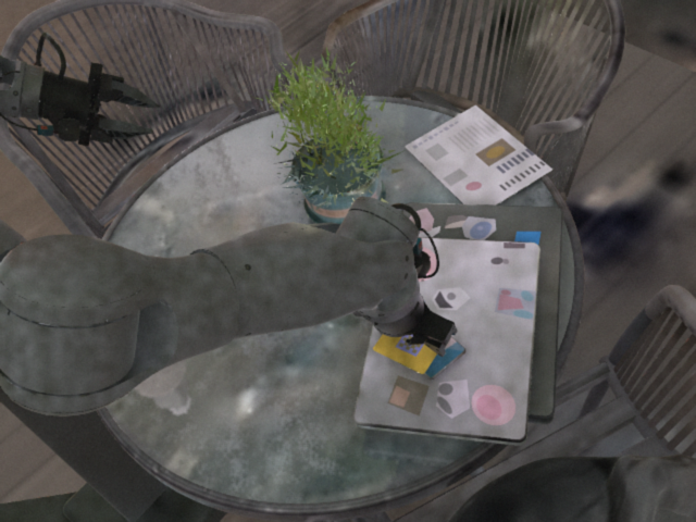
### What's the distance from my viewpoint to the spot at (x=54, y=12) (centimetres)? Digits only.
165

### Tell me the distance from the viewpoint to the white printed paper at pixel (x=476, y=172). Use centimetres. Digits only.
129

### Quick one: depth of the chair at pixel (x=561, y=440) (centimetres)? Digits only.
129

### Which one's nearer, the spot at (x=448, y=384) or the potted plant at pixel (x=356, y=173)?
spot at (x=448, y=384)

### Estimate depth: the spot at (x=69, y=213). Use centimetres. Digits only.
146

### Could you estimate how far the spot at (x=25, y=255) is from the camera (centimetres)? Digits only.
56

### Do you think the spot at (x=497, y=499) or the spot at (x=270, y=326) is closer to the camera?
spot at (x=270, y=326)

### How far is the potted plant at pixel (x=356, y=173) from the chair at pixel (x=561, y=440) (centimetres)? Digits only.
56

